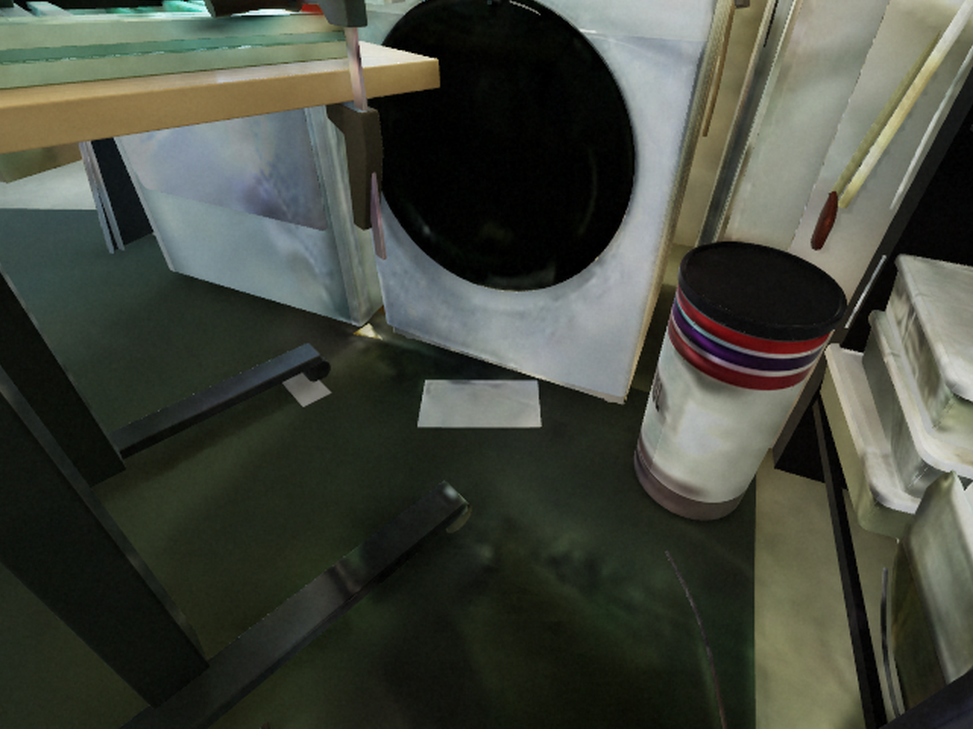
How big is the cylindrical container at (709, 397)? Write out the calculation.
Real span ≈ 55.5 cm
Edges: (648, 492), (783, 250)
Span in pixels = sqrt((783 - 648)^2 + (492 - 250)^2) = 277 px
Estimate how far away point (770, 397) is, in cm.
79.8
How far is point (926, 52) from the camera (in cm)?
69.6
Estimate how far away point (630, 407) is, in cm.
125.8
